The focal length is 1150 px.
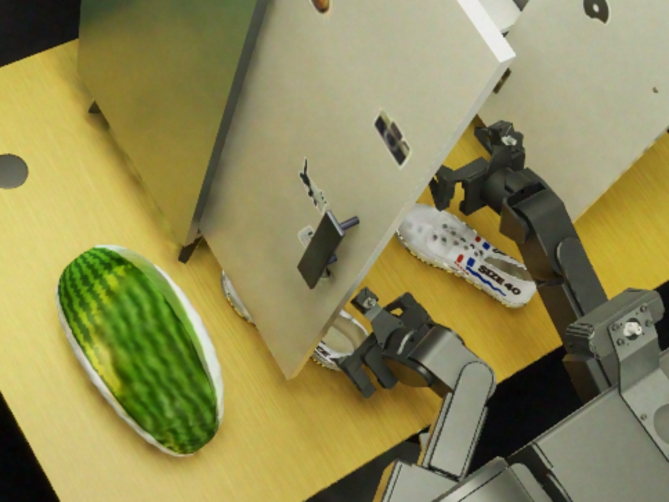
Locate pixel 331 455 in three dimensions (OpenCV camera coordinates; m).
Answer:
(-0.005, 0.298, 1.670)

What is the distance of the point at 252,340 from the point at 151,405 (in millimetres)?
238

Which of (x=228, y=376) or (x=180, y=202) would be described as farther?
(x=228, y=376)

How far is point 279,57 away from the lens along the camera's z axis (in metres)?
1.168

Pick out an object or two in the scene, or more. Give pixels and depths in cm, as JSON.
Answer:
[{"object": "white canvas sneaker", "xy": [448, 249], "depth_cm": 179.8}]

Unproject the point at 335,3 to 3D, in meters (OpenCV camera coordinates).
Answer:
(0.001, -0.221, 1.026)

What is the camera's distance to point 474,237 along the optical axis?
1.817 metres

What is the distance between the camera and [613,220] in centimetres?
195.5

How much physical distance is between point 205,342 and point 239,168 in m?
0.286

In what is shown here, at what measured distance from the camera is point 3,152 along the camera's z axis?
5.714 ft

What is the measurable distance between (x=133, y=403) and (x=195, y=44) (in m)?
0.510

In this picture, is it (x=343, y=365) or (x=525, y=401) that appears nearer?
(x=343, y=365)

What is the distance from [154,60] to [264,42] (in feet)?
0.872

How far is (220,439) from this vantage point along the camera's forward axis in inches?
64.63

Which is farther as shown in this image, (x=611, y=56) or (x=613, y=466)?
(x=611, y=56)

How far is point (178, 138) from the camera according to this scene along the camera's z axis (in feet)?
4.749

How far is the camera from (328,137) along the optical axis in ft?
3.765

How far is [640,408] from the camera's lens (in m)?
1.068
